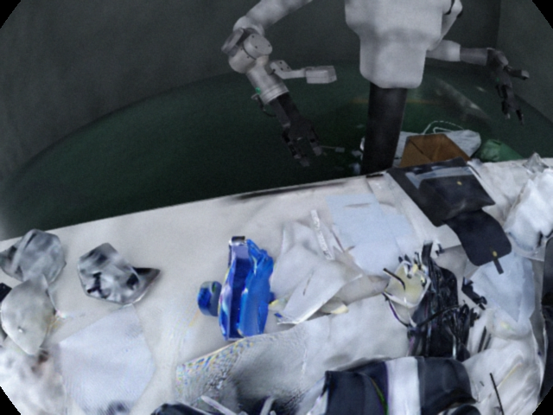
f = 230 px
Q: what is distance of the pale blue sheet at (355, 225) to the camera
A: ~541 millimetres
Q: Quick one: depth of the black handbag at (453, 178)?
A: ~492 millimetres
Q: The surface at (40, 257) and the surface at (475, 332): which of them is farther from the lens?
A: the surface at (40, 257)
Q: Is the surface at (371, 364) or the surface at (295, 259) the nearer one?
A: the surface at (371, 364)
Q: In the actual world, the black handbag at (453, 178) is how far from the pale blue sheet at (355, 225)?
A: ~322 millimetres
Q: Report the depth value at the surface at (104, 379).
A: ~323 millimetres
